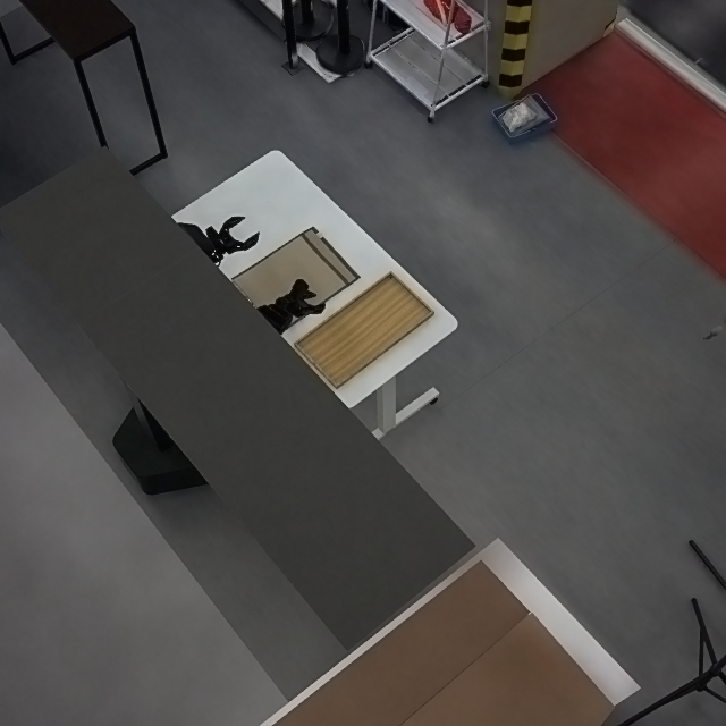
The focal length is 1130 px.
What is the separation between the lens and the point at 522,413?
5183mm

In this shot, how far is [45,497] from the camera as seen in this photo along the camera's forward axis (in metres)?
5.019

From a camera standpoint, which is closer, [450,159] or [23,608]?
[23,608]

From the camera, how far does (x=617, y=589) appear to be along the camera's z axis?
476.2 cm

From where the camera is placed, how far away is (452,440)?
5.121 metres

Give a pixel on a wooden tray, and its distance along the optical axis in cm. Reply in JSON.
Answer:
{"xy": [335, 346], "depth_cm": 445.4}

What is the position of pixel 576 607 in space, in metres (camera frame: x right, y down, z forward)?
(0.893, 1.020, 4.726)

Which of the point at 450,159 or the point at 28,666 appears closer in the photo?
the point at 28,666

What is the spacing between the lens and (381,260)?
4657 mm

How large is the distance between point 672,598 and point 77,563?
252.5 centimetres

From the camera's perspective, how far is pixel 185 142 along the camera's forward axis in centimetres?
602.4

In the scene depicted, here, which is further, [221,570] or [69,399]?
[69,399]

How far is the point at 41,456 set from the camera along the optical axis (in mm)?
5119

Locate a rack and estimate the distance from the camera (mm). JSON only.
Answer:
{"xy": [433, 43], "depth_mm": 5706}

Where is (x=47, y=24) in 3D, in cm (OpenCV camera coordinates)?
(-144.9, -155.3, 519.5)

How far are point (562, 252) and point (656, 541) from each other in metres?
1.545

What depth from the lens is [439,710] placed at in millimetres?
4519

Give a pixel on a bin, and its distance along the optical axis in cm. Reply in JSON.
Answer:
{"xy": [517, 137], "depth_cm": 593.3}

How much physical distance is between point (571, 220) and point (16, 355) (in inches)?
110.46

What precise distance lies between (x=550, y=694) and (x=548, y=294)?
75.90 inches
